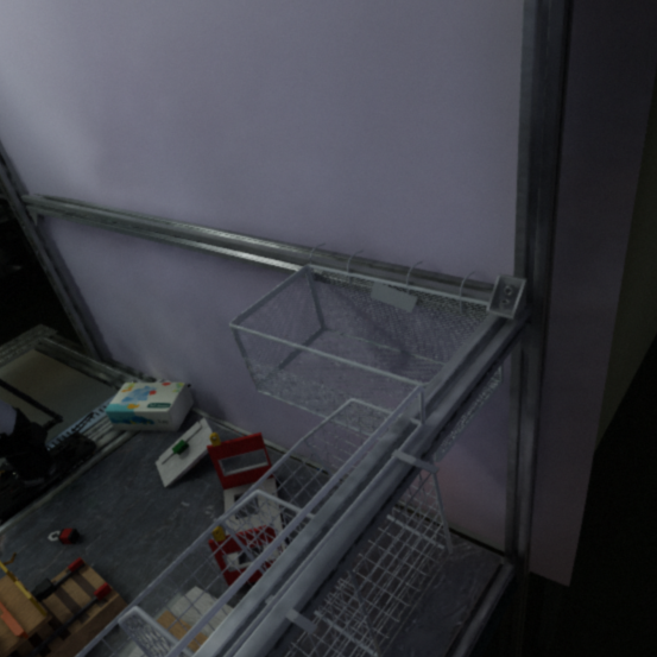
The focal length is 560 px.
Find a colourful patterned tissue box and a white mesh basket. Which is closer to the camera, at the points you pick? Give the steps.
Colourful patterned tissue box: at (177, 399), depth ≈ 108.1 cm
White mesh basket: at (377, 292), depth ≈ 65.4 cm
Compare the depths: 65.4 < 108.1
Closer: white mesh basket
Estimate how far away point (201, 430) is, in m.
1.004
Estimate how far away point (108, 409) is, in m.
1.079
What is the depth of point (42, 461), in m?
0.988
